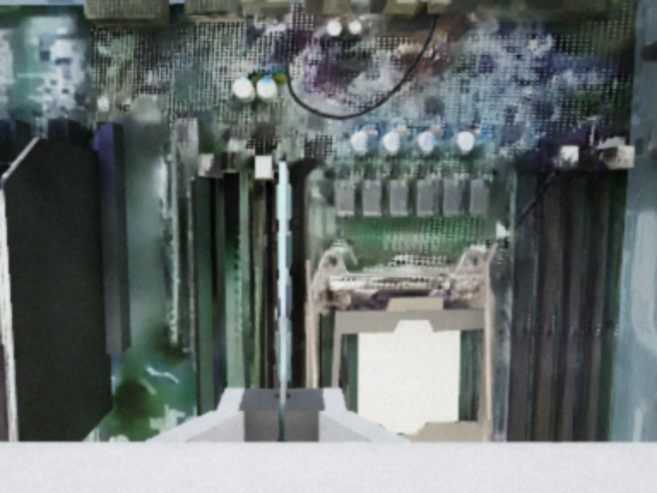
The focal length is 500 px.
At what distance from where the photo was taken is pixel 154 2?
0.588 feet

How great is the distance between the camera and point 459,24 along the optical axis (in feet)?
0.650

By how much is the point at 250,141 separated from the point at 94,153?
5.9 centimetres

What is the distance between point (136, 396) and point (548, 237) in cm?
18.1

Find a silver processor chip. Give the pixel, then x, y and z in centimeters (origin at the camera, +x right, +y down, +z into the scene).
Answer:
[402,380], at (3.0, 5.4, 20.1)

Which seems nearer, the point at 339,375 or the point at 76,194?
the point at 76,194

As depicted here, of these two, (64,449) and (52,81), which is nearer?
(64,449)

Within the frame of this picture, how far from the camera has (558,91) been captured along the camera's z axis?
0.664 feet

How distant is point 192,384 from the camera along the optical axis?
0.679 ft

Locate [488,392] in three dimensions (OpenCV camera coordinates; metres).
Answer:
(0.060, 0.055, 0.192)

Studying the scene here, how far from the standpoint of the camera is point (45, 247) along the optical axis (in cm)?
14.6

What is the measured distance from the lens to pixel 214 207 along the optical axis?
19.3 cm

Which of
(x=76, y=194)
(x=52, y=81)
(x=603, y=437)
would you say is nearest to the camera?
(x=76, y=194)

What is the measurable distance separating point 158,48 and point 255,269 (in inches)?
3.77

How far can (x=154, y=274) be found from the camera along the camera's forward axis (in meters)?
0.202

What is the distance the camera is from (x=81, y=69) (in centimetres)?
19.2

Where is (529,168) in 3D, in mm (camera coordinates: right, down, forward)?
(75, -29, 191)

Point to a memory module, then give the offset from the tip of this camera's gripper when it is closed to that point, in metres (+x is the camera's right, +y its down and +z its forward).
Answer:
[281, 197], offset (0.001, -0.057, -0.014)

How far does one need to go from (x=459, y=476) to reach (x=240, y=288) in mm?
137
